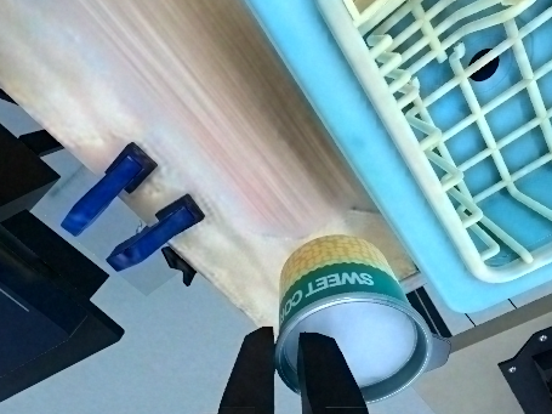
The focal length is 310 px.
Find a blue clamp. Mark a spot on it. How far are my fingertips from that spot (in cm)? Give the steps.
Where the fingertips would meet: pixel (286, 347), depth ≈ 13.3 cm
Blue clamp: pixel (124, 165), depth ≈ 22.1 cm
Ahead = object depth - fingertip depth = 22.1 - 13.3 = 8.8 cm
Right of the fingertips ≈ -11.4 cm
Down from the fingertips ≈ -10.1 cm
Straight-line distance = √(ahead² + right² + down²) = √(8.8² + (-11.4)² + (-10.1)²) = 17.6 cm
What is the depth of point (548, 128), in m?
0.18
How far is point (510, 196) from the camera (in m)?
0.20
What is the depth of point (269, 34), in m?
0.13
